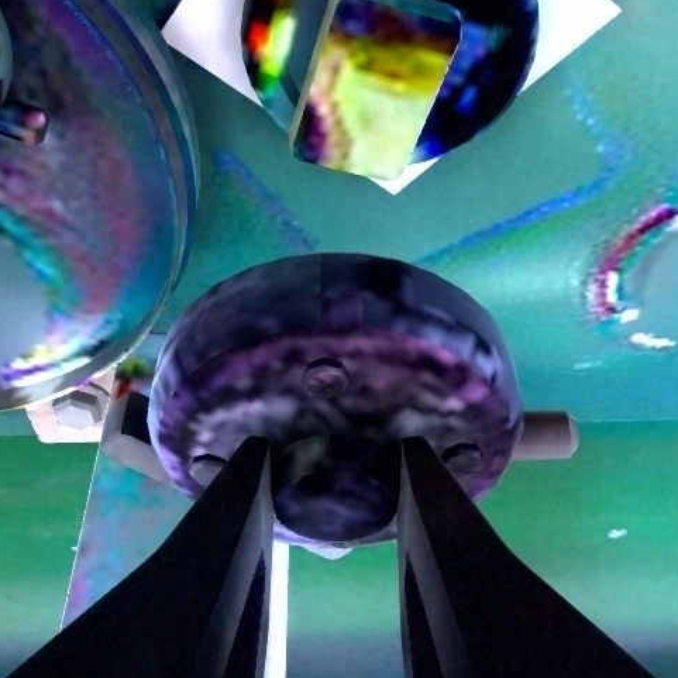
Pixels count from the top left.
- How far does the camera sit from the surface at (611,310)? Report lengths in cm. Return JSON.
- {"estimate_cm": 22.9}
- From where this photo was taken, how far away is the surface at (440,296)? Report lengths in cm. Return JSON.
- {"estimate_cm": 10.8}
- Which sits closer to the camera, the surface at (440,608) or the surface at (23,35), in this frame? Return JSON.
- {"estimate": "surface at (440,608)"}
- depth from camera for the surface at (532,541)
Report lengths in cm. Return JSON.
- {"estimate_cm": 31.9}
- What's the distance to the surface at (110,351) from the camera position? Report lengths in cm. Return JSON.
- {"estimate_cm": 21.0}
